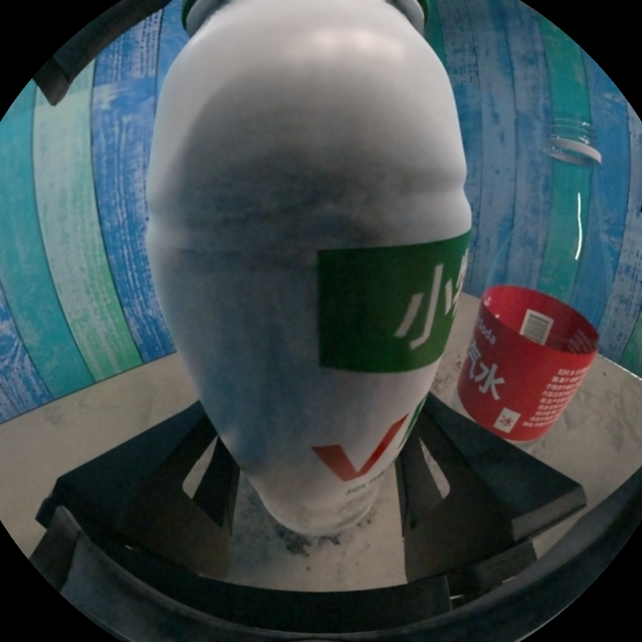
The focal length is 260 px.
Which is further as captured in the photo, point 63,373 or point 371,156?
point 63,373

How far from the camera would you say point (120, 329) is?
0.305 meters

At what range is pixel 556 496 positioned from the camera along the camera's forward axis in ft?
0.079

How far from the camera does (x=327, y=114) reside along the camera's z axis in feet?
0.052

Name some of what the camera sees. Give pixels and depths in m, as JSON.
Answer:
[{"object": "white bottle", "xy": [252, 184], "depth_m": 0.018}, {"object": "clear bottle", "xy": [498, 389], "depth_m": 0.096}]

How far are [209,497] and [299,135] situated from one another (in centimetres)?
9.8

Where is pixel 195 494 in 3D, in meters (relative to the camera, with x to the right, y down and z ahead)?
(-0.043, 0.060, 0.069)

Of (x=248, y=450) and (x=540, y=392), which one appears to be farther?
(x=540, y=392)

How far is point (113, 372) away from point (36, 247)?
0.226 metres

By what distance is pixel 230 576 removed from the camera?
4.36 inches

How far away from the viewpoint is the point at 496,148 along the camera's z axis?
365 millimetres

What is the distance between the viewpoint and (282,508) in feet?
0.235

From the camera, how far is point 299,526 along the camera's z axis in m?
0.086

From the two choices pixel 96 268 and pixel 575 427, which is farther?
pixel 96 268

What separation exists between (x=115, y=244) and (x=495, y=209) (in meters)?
0.681

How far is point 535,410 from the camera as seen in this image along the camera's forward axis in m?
0.084

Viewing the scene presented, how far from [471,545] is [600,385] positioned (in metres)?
0.438

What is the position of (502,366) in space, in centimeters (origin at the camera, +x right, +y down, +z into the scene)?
(7.8, 2.0, 9.2)
